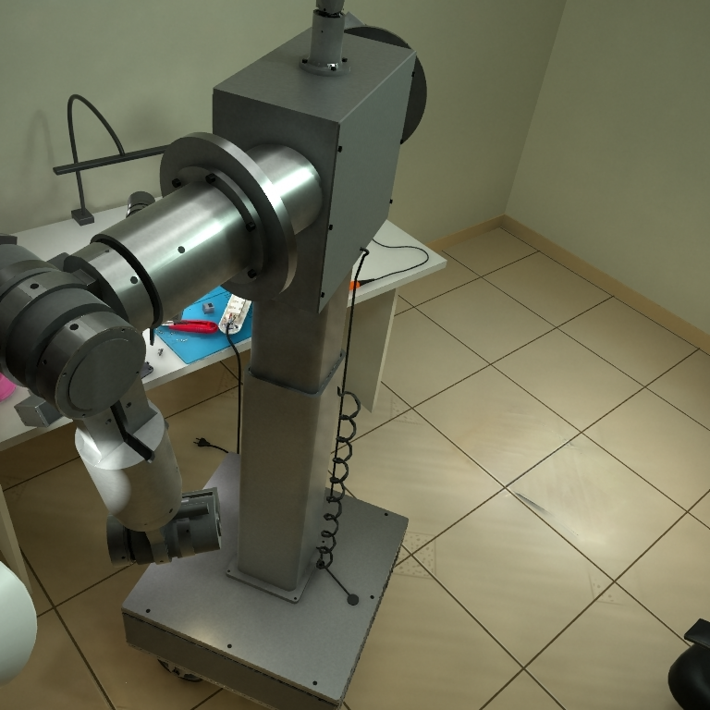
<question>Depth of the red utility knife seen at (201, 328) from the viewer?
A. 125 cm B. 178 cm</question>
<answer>B</answer>
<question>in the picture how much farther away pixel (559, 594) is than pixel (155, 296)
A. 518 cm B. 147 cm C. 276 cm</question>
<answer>B</answer>
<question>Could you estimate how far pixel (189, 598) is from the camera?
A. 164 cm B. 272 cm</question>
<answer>A</answer>
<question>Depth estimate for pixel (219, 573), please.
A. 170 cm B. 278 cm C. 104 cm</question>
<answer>A</answer>
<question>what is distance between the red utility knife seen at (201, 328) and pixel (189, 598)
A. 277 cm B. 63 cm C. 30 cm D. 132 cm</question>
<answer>B</answer>
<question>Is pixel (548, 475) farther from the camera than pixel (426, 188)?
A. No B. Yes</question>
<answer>A</answer>
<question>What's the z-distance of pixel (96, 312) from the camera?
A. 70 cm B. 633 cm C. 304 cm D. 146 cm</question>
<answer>A</answer>
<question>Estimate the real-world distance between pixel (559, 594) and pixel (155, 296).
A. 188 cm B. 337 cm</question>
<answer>A</answer>
